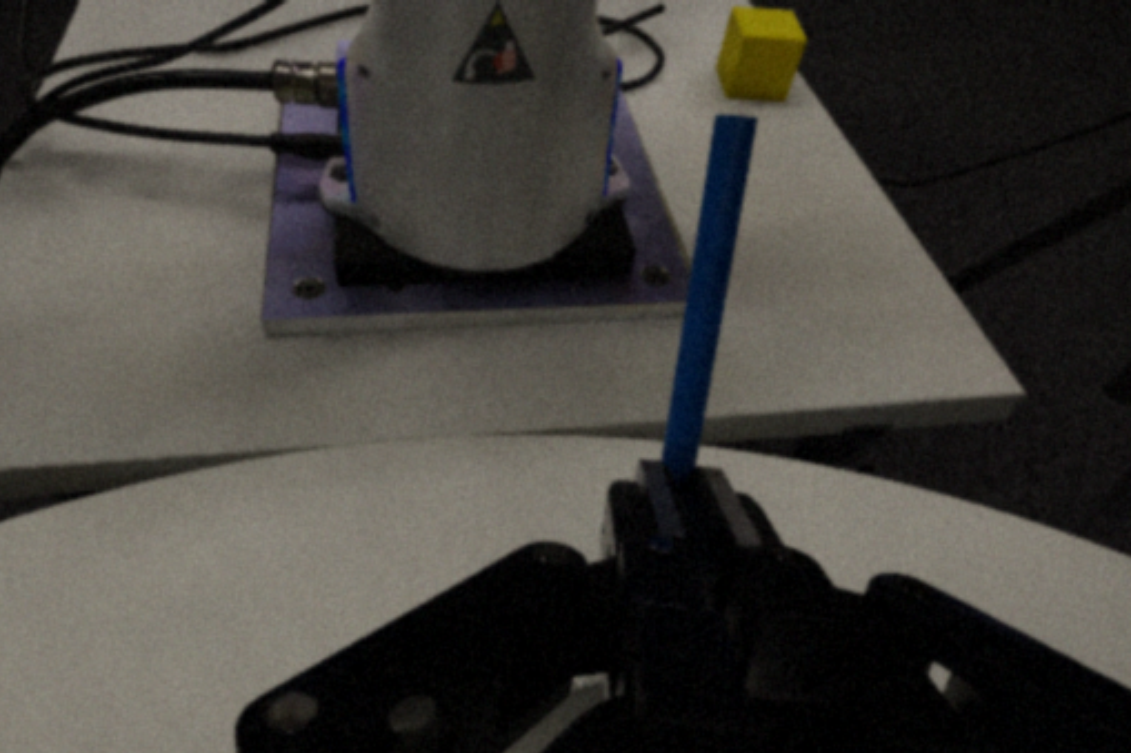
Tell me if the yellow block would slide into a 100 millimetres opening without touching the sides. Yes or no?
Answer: yes
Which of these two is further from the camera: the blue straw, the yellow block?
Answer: the yellow block
